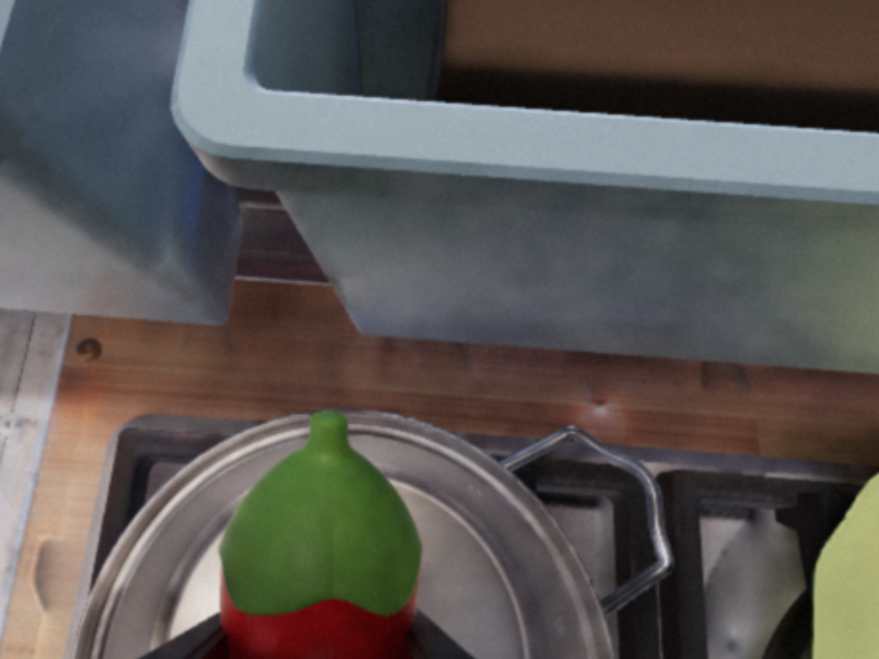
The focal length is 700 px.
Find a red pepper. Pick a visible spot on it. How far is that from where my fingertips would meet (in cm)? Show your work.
Where the fingertips would meet: at (318, 622), depth: about 11.2 cm
Red pepper: at (360, 547), depth: about 8.3 cm
Ahead = object depth - fingertip depth = 8.3 - 11.2 = -2.9 cm
Right of the fingertips: about 0.7 cm
Down from the fingertips: about -2.2 cm
Distance = sqrt(ahead^2 + right^2 + down^2) = sqrt((-2.9)^2 + 0.7^2 + (-2.2)^2) = 3.7 cm
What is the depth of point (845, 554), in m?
0.152
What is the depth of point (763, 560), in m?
0.178
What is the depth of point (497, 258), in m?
0.073
